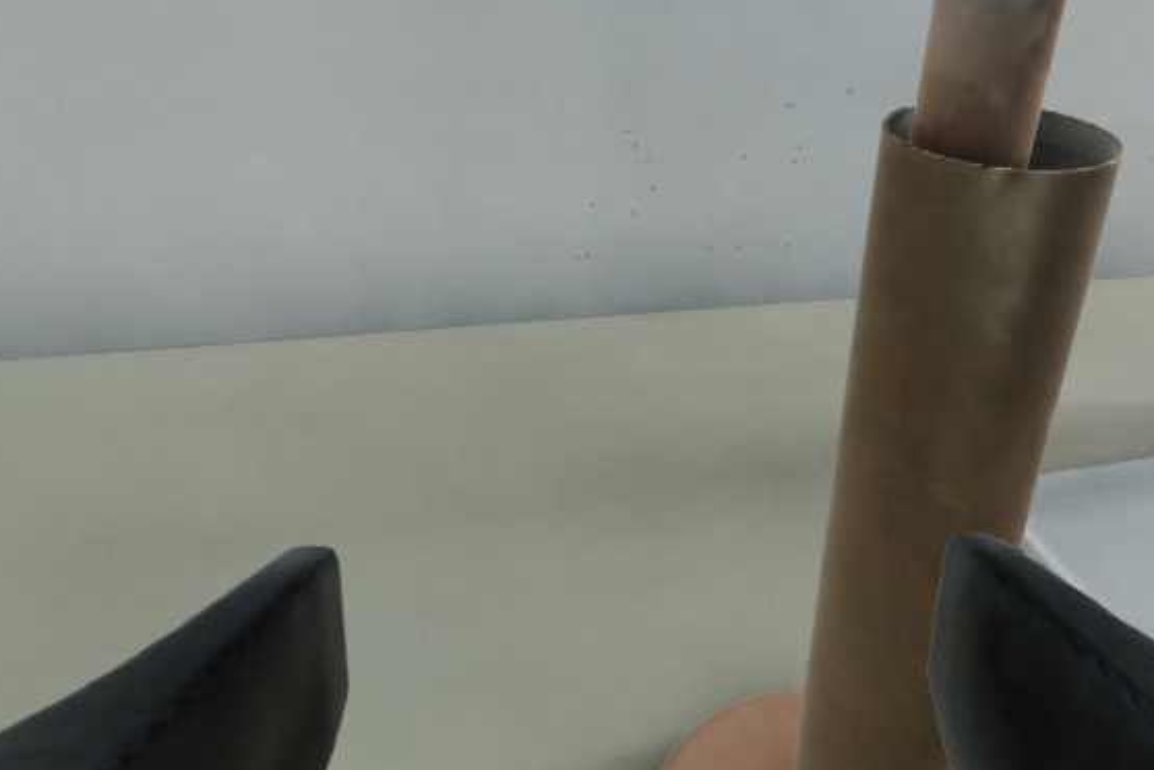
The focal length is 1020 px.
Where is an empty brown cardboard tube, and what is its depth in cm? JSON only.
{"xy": [946, 419], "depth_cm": 22.6}
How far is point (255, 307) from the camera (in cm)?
64.1
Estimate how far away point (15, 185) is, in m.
0.572
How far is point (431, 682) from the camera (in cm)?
42.0
